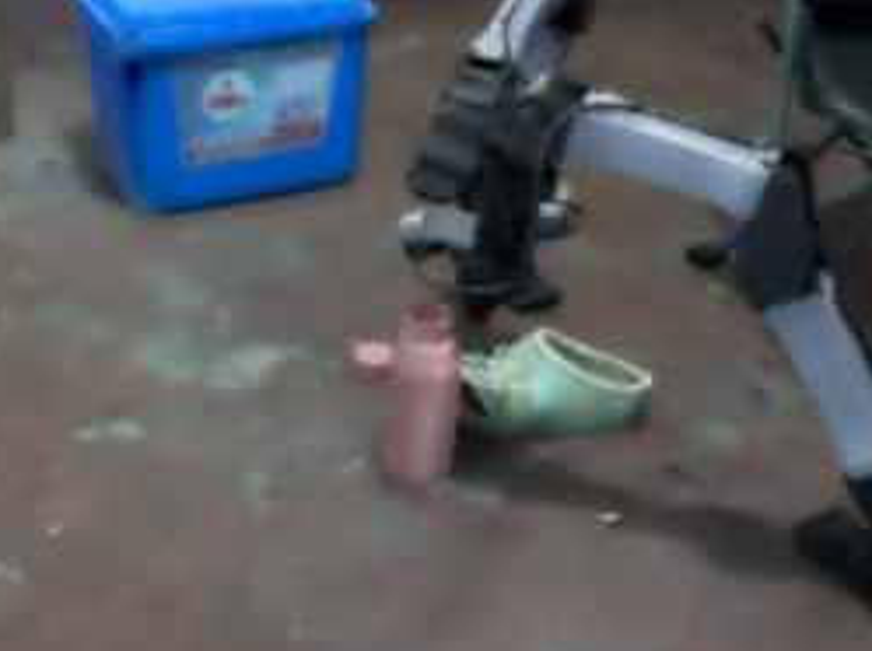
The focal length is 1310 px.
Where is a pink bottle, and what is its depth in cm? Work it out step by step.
Pixel: (418, 379)
Edge pixels: (416, 486), (430, 304)
Apparent span = sqrt((430 - 416)^2 + (486 - 304)^2) = 183 px
True span: about 20.5 cm
Distance = focal length * true span / apparent span = 1310 * 20.5 / 183 = 146.7 cm
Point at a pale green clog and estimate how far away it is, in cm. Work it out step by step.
Pixel: (607, 397)
Edge pixels: (548, 329), (555, 430)
Apparent span = sqrt((555 - 548)^2 + (430 - 329)^2) = 101 px
True span: about 12.3 cm
Distance = focal length * true span / apparent span = 1310 * 12.3 / 101 = 159.5 cm
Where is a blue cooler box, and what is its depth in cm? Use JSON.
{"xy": [190, 5], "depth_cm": 188.0}
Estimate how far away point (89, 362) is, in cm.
167.7
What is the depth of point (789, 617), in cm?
129.6
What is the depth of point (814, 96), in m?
1.565
